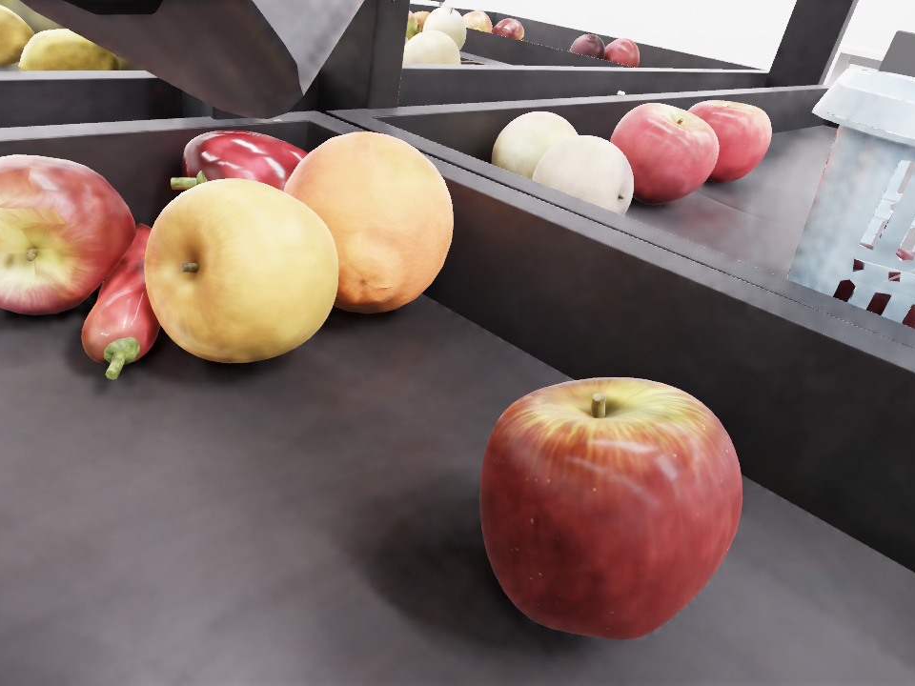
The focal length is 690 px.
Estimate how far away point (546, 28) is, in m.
1.66
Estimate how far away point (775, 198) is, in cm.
76.0
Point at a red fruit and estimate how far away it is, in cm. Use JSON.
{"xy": [8, 227], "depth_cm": 29.9}
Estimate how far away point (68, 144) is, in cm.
38.8
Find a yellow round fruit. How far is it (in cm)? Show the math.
Position in the image: (274, 286)
Endpoints: (144, 270), (338, 270)
Size in pixels = 338 − 144 = 194 px
True size ≈ 8.3 cm
Depth = focal length × true size / size in pixels = 690 × 8.3 / 194 = 29.5 cm
